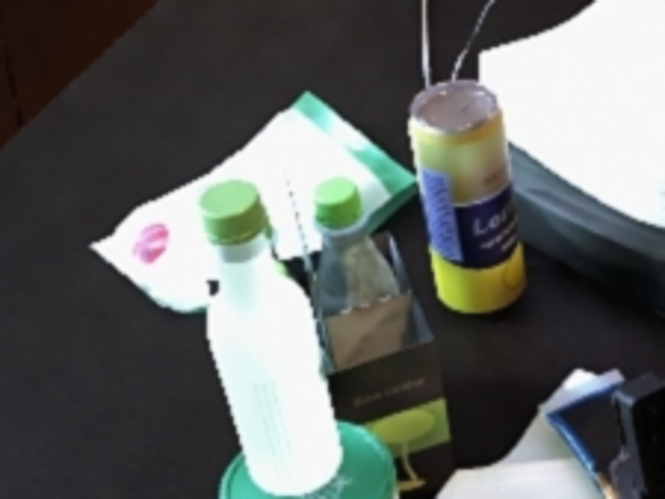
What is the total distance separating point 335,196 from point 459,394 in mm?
171

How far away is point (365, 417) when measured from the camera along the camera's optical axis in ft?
3.264

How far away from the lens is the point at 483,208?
3.612 ft

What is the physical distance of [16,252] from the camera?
51.04 inches

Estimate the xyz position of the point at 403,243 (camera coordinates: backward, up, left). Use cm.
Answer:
(-122.8, 0.4, -4.8)

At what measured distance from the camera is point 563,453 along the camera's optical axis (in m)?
1.032

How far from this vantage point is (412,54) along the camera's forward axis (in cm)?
141.7

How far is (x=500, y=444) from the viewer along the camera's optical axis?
106.0cm

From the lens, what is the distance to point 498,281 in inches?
44.76

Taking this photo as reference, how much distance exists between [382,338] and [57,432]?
0.231 metres

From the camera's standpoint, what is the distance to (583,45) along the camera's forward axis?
1219 mm

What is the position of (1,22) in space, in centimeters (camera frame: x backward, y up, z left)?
(-220.0, 27.1, 39.3)

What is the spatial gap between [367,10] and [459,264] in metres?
0.411

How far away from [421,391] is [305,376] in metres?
0.172

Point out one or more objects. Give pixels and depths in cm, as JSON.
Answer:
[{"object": "frosted bottle", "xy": [285, 382], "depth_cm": 83.0}]
